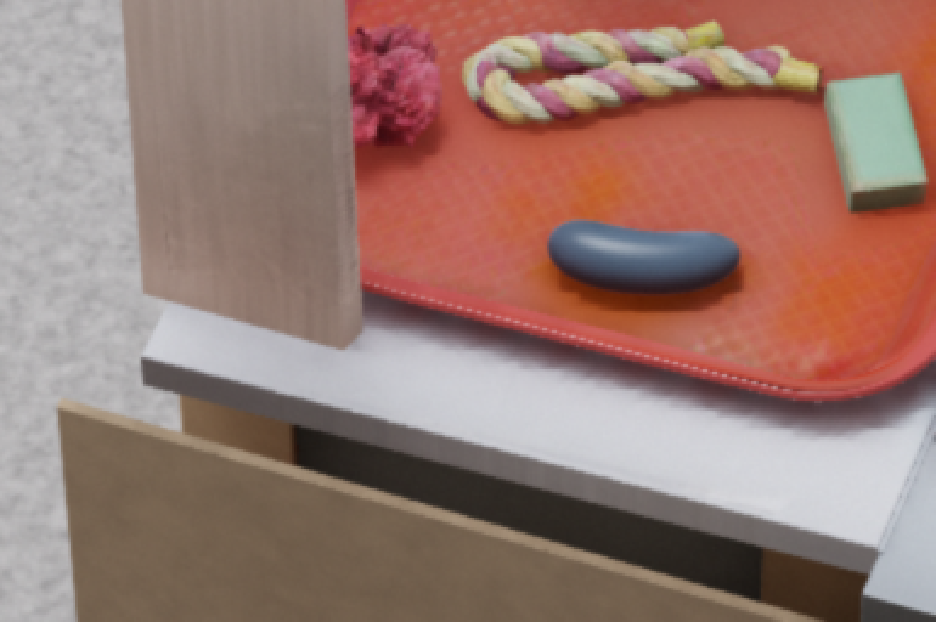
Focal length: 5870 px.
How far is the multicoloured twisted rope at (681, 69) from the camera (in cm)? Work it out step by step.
Physical span ≈ 13.7 cm
Edge pixels: (461, 81), (804, 63)
Span in pixels = √((804 − 461)² + (81 − 63)²) = 343 px
Distance from the camera = focal length × physical span ÷ span in pixels = 5870 × 13.7 ÷ 343 = 234.5 cm
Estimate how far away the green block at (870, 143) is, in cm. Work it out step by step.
Physical span ≈ 3.3 cm
Edge pixels: (836, 151), (916, 133)
Span in pixels = √((916 − 836)² + (151 − 133)²) = 82 px
Distance from the camera = focal length × physical span ÷ span in pixels = 5870 × 3.3 ÷ 82 = 236.2 cm
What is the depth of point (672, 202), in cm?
232.3
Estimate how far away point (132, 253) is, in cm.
332.4
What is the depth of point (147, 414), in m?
3.240
